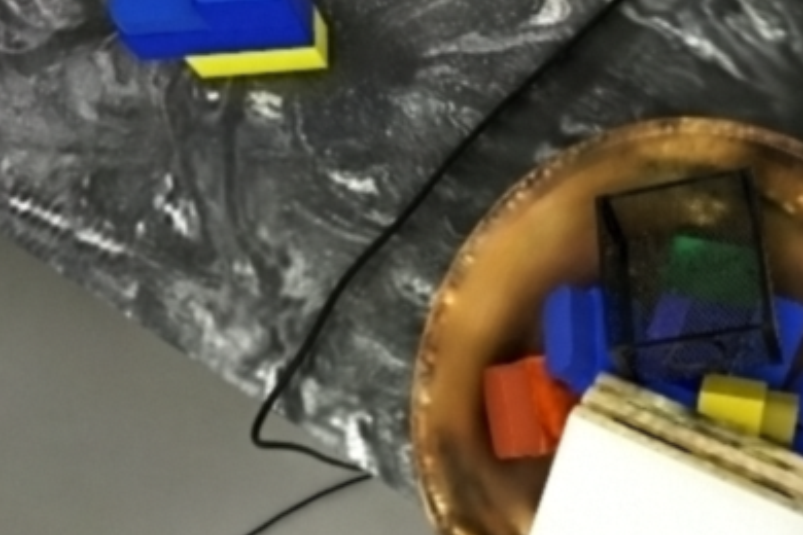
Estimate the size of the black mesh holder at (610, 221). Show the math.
Actual size ≈ 12.3 cm
Edges: (670, 181), (697, 374)
Apparent size = √((697 − 670)² + (374 − 181)²) = 195 px
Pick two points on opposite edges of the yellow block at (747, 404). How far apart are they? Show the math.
Actual size ≈ 5.9 cm
Edges: (702, 387), (796, 423)
Apparent size = √((796 − 702)² + (423 − 387)²) = 101 px
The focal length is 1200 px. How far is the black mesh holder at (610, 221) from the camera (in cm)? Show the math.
Distance = focal length × actual size ÷ apparent size = 1200 × 12.3 ÷ 195 = 75.7 cm
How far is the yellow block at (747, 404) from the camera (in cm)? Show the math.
Distance = focal length × actual size ÷ apparent size = 1200 × 5.9 ÷ 101 = 70.1 cm
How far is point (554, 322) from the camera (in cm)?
77.6
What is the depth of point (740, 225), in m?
0.796
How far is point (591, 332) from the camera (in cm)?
76.8
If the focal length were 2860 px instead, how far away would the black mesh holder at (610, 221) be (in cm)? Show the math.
Distance = focal length × actual size ÷ apparent size = 2860 × 12.3 ÷ 195 = 180.4 cm
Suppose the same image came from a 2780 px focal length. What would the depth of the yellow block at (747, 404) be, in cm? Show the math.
Distance = focal length × actual size ÷ apparent size = 2780 × 5.9 ÷ 101 = 162.4 cm
